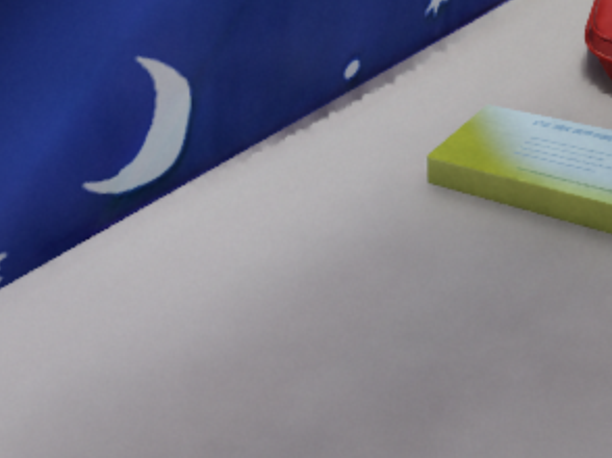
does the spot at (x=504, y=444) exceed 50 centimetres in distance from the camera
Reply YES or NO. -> NO.
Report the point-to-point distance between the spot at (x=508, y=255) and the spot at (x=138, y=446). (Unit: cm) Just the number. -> 15.9
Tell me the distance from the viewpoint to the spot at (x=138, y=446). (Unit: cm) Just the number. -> 26.5
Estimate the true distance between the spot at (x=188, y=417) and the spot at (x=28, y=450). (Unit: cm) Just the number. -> 5.0
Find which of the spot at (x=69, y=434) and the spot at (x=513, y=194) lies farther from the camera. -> spot at (x=513, y=194)
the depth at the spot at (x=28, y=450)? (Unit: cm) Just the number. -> 26.7
